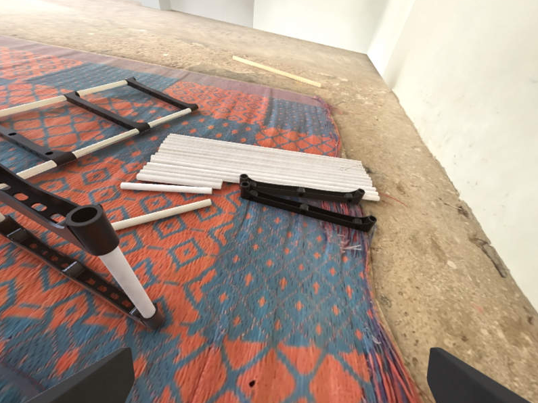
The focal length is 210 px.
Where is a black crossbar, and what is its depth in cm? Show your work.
Position in the image: (319, 213)
Opposite edges: (240, 188), (373, 225)
Size in the image = √((373 - 240)² + (225 - 188)²) = 138 px
Physical size ≈ 29.2 cm
Depth = focal length × physical size / size in the image = 210 × 29.2 / 138 = 44.4 cm
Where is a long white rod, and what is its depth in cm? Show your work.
Position in the image: (338, 172)
Opposite edges: (159, 147), (368, 176)
Size in the image = √((368 - 159)² + (176 - 147)²) = 211 px
Physical size ≈ 57.5 cm
Depth = focal length × physical size / size in the image = 210 × 57.5 / 211 = 57.2 cm
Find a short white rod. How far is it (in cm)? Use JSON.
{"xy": [146, 187], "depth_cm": 43.9}
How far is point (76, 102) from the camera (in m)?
0.64
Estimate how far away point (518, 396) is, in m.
0.05
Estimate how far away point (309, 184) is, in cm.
53.6
